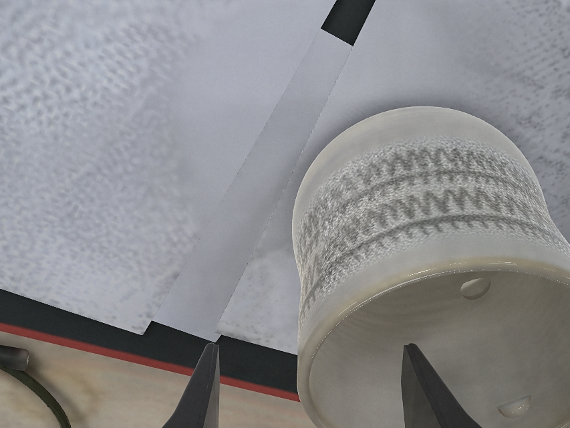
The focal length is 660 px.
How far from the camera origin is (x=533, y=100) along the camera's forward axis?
231 mm

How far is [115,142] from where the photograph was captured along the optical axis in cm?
23.8

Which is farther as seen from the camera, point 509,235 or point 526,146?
point 526,146

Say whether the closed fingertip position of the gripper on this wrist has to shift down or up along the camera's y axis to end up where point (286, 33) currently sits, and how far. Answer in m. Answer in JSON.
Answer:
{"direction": "up", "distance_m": 0.095}

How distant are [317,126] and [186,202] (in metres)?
0.060

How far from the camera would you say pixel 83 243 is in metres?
0.268

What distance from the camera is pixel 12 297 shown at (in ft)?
0.956

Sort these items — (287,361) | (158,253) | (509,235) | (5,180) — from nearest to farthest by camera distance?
(509,235)
(5,180)
(158,253)
(287,361)

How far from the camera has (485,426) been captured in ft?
0.719

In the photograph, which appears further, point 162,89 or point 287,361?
point 287,361

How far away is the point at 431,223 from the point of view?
6.83 inches

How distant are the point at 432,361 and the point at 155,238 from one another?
0.117 meters

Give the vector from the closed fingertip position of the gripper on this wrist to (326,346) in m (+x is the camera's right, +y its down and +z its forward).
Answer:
(0.007, 0.007, 0.058)

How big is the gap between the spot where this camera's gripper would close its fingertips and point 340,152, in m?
0.077

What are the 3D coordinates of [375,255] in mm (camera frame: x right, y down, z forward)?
(24, 11, 173)

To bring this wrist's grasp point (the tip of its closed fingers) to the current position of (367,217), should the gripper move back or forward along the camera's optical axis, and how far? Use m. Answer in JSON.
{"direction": "forward", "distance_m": 0.022}

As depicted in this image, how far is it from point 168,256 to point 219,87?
0.268 ft

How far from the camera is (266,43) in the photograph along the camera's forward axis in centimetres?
21.6

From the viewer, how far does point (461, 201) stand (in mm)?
180

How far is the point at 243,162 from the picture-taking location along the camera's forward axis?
0.245m

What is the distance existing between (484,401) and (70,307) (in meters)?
0.176

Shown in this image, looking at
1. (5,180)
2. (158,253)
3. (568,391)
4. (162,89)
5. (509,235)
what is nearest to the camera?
(509,235)

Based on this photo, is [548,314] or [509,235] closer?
[509,235]

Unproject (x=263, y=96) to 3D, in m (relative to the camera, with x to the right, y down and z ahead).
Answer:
(-0.007, -0.040, 0.228)

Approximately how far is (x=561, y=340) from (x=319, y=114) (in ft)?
0.354

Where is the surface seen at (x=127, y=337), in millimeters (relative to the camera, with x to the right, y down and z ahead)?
(-74, 58, 309)

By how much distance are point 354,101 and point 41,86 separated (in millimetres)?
107
